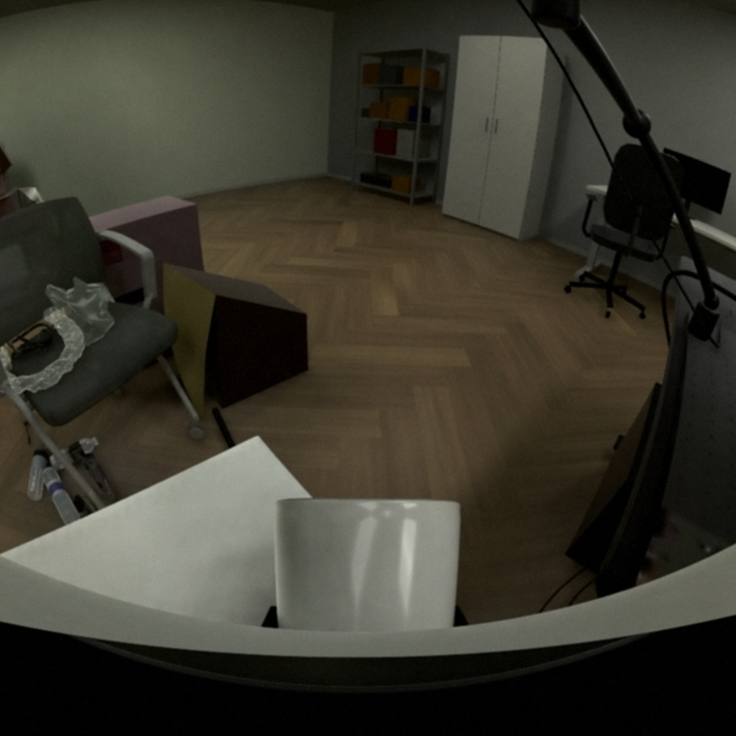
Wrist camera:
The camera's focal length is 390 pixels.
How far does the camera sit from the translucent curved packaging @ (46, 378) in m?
0.698 meters

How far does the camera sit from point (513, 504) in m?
1.114 meters

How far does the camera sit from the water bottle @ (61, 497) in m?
0.891 meters

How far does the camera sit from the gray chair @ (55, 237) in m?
0.892 meters

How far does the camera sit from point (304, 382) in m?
1.531 meters

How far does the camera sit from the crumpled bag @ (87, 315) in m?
0.868 meters

